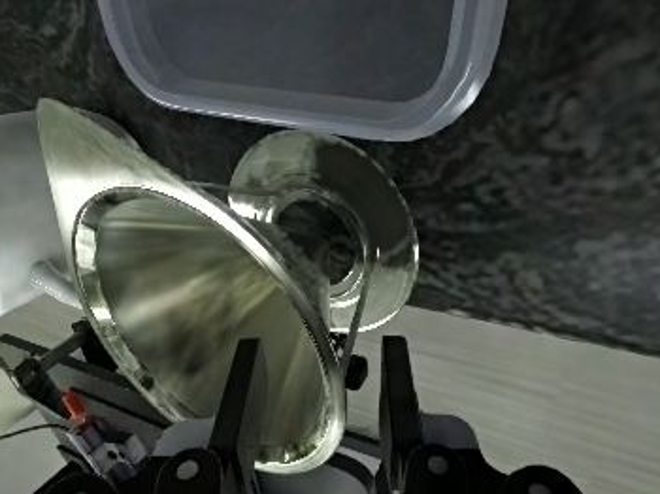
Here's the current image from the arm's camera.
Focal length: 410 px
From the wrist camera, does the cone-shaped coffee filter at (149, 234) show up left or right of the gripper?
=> left
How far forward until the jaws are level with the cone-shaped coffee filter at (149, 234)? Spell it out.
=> thirty-six millimetres
